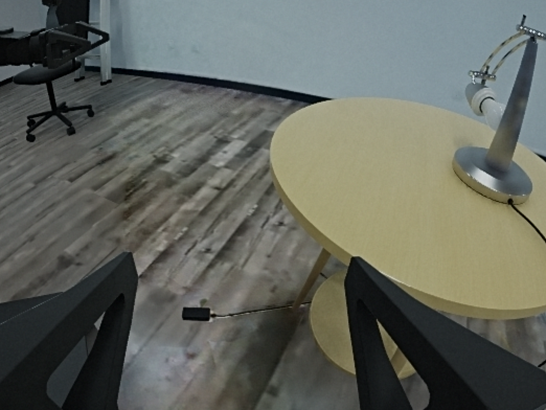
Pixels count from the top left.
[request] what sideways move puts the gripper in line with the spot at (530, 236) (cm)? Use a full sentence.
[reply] To be in line with the spot at (530, 236), the fingertips should slide 38.8 cm right.
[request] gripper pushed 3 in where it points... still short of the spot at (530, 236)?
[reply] Yes
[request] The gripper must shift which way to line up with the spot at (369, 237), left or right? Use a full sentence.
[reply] In this image, the spot at (369, 237) sits on the gripper's right.
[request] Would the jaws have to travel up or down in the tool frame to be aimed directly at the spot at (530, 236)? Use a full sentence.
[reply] In the gripper's own frame, pointing straight at the spot at (530, 236) requires the gripper to move down.
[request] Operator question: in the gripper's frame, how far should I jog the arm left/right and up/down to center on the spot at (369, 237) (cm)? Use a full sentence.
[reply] Aligning the claw with the spot at (369, 237) in the gripper frame takes 13.7 cm right and 14.7 cm down.
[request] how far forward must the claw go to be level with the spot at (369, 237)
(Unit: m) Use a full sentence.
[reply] Along where the gripper points, the separation between its tips and the spot at (369, 237) is 0.186 m.
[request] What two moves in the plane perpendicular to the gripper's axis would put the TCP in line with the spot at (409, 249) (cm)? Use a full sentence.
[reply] The sideways and vertical offset from the gripper's axis to the spot at (409, 249) is 18.0 cm right and 14.8 cm down.
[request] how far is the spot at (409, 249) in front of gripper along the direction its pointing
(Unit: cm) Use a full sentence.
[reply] The forward offset of the spot at (409, 249) from the gripper's fingertips along the gripper's pointing direction is 16.5 cm.
